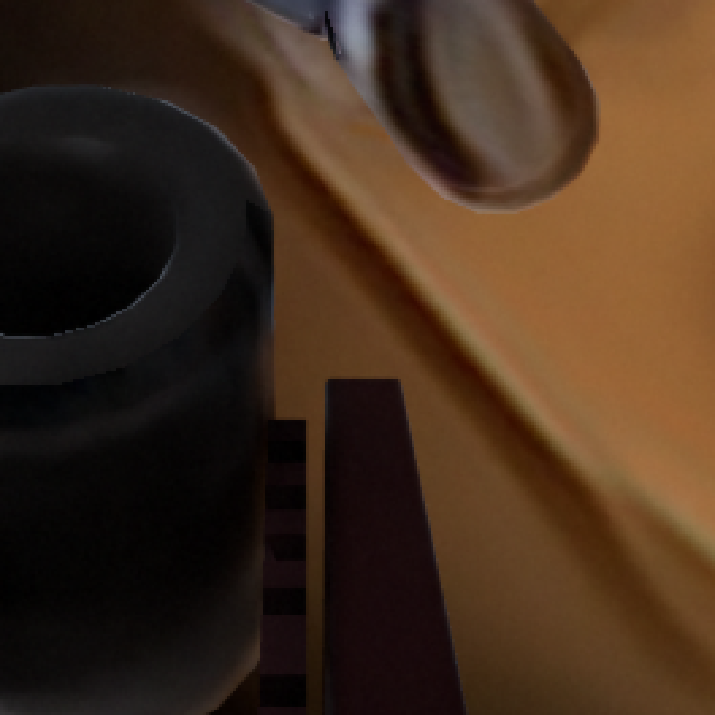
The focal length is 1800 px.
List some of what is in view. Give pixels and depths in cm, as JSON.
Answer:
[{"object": "socket", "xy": [120, 329], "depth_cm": 8.2}]

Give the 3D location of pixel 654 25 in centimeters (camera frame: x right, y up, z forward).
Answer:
(3.6, 4.0, 21.9)

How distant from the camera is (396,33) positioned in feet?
0.652

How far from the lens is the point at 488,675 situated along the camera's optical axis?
0.197 metres

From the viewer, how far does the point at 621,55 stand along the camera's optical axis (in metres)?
0.220

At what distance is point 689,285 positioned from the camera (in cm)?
20.9

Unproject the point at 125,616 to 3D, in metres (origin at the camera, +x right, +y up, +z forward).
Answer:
(-0.012, -0.013, 0.093)

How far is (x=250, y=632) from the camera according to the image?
0.103 metres

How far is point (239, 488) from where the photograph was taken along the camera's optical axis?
92mm

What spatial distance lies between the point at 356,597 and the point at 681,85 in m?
0.150

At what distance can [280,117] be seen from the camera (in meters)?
0.230

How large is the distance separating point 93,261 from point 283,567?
0.024 m

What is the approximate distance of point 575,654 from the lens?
198 millimetres
